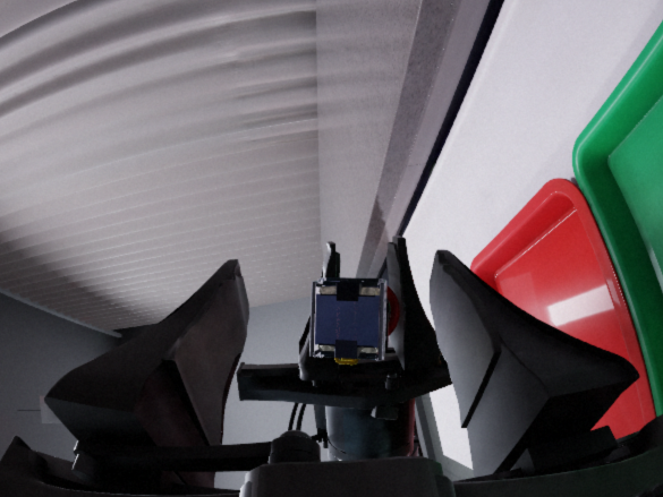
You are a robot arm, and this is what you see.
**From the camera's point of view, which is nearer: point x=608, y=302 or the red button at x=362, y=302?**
the red button at x=362, y=302

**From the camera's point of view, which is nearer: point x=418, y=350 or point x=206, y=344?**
point x=206, y=344

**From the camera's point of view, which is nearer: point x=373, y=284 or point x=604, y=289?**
point x=373, y=284

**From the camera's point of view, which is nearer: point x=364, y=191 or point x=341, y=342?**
point x=341, y=342

